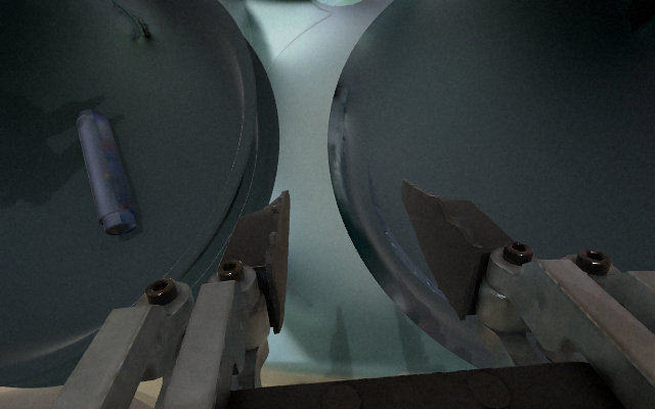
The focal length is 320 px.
Distance between the surface at x=511, y=323 and the surface at x=369, y=384 please
Answer: The distance is about 4.3 cm.
Is the surface at x=156, y=188 or is the surface at x=25, y=397 the farther one from the camera?
Answer: That would be the surface at x=25, y=397.
Which is nearer in depth, the surface at x=511, y=323 or the cylinder at x=99, y=144?
Answer: Going with the surface at x=511, y=323.
Give me the range from the camera to the surface at x=540, y=147.
Answer: Looks like 29.3 cm.
How far away from the viewer does the surface at x=417, y=245 sit?
Answer: Roughly 26.9 cm from the viewpoint.
What's the distance from my viewpoint to the surface at x=26, y=175?
Answer: The camera is 30.3 cm from the surface at x=26, y=175.
Find the distance between the surface at x=369, y=384 and the camera.
Answer: Roughly 4.3 cm.
